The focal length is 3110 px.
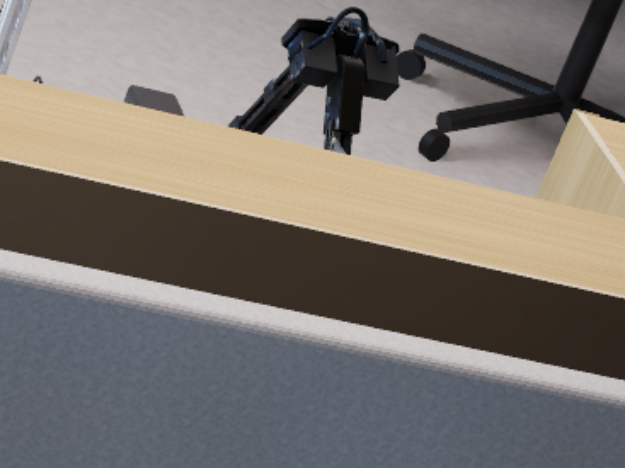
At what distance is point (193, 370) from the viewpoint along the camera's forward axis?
2304mm

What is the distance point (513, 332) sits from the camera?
2.50 m

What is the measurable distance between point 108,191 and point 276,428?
0.721 feet

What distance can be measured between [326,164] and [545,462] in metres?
0.31

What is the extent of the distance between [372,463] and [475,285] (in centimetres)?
18.3

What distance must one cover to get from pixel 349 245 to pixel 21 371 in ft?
0.99

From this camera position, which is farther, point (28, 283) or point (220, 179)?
point (220, 179)

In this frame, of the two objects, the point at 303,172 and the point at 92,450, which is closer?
the point at 92,450

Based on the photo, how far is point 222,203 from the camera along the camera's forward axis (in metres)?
2.39

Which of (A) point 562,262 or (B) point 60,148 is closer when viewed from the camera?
(B) point 60,148

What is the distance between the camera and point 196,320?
2.28m

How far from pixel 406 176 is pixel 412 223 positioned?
0.09 metres

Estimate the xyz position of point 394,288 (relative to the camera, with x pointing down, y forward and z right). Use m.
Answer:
(0.043, 2.456, 0.065)

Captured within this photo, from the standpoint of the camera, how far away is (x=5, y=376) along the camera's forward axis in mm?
2269

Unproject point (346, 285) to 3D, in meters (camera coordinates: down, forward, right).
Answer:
(0.040, 2.444, 0.027)

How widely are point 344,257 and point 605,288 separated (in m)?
0.23

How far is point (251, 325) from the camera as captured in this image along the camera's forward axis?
7.544 feet

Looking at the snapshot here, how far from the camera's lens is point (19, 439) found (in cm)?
229.8

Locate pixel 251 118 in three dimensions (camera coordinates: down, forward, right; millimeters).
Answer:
(-113, 3020, -60)

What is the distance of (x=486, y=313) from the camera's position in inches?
97.98

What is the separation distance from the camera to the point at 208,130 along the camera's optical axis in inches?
98.92
